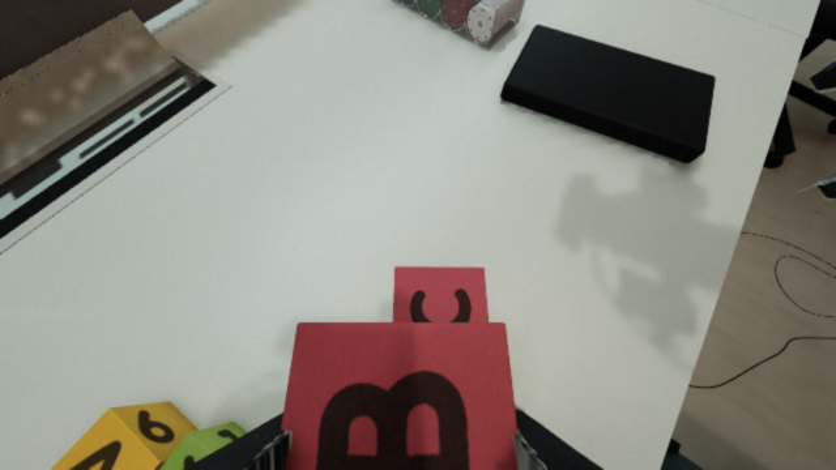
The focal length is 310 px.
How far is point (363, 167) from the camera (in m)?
0.321
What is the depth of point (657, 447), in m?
0.223
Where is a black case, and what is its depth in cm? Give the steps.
Location: (628, 111)
Edge pixels: (513, 64), (709, 122)
Span in pixels = √((709 − 513)² + (122 − 64)²) = 204 px
Physical span ≈ 20.7 cm
Depth = focal length × physical span ÷ span in pixels = 310 × 20.7 ÷ 204 = 31.5 cm
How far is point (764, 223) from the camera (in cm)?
112.7
